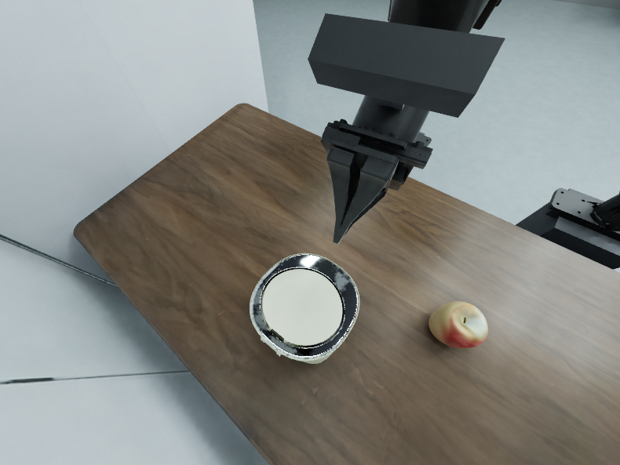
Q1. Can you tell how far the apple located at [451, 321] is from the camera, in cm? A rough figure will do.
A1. 36 cm

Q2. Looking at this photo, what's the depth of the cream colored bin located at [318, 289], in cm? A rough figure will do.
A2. 31 cm

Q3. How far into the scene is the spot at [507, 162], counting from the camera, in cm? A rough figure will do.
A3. 168 cm

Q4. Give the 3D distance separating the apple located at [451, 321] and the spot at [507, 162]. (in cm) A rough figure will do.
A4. 174 cm

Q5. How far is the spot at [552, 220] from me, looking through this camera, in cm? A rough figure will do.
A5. 64 cm

